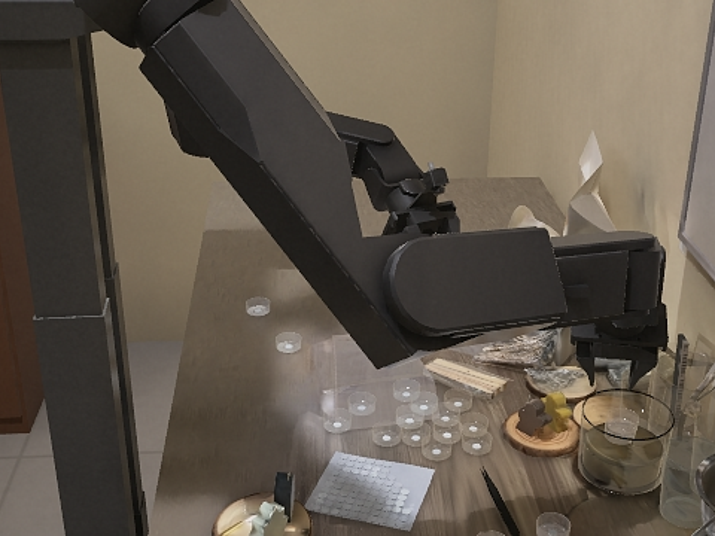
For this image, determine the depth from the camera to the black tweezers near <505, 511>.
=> 114.2cm
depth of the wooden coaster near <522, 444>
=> 125.2cm
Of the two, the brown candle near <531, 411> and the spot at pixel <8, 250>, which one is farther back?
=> the spot at pixel <8, 250>
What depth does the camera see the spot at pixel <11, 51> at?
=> 100.1cm
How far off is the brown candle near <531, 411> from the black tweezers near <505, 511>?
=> 15.2cm
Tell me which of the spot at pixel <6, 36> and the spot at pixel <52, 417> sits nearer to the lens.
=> the spot at pixel <6, 36>
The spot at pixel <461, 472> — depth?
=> 121.6cm
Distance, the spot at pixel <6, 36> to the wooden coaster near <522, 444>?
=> 74.1cm
